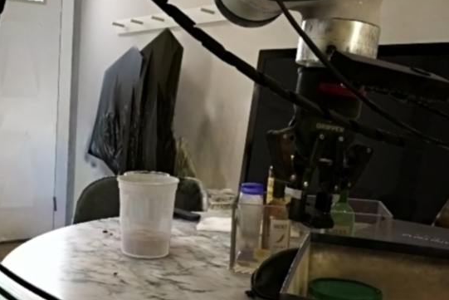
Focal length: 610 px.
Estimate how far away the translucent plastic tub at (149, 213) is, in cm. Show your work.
Real size: about 9.8 cm
Edge pixels: (119, 216), (172, 216)
Apparent size = 172 - 119 = 53 px
Distance = focal length * real size / apparent size = 610 * 9.8 / 53 = 112.8 cm
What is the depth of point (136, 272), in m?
1.022
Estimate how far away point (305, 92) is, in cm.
68.9
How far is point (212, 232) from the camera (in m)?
1.340
